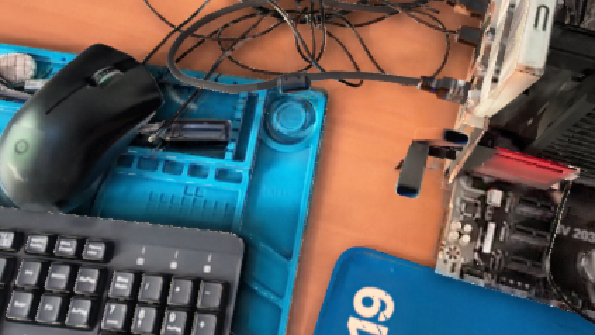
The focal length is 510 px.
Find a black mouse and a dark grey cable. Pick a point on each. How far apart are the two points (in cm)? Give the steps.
Black mouse: pixel (61, 134), depth ≈ 33.2 cm
Dark grey cable: pixel (291, 79), depth ≈ 35.1 cm
Gap across the image ≈ 15.2 cm
Depth gap = 35.1 - 33.2 = 1.9 cm
Total distance = √(gap across the image² + depth gap²) = √(15.2² + 1.9²) = 15.3 cm
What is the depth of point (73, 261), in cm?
33.5
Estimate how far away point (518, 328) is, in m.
0.341
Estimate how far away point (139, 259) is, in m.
0.335
